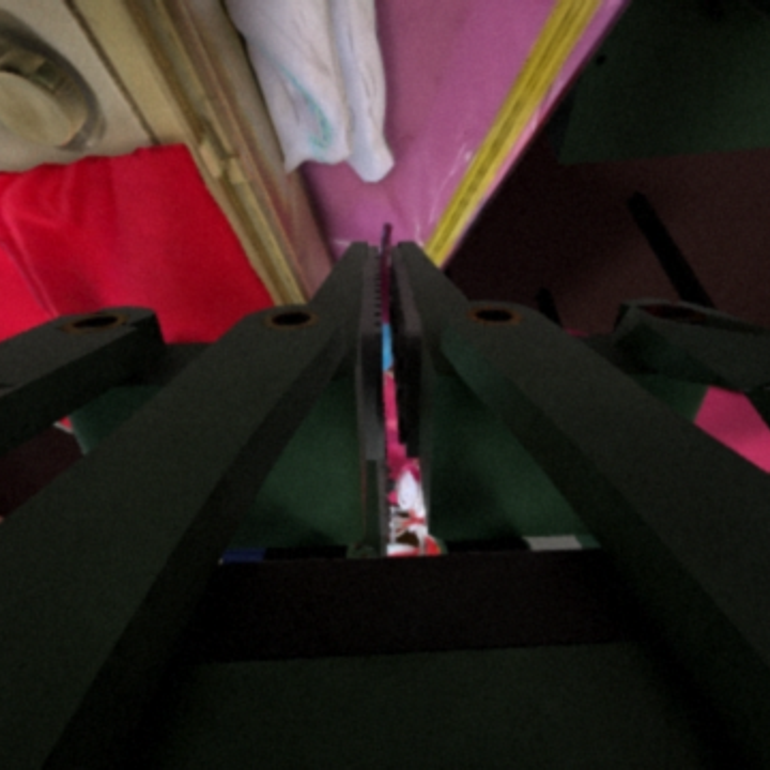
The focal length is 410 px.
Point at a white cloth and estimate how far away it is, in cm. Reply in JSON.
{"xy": [291, 54], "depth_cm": 16.9}
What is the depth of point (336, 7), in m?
0.17
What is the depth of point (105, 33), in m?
0.12
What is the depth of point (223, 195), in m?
0.17
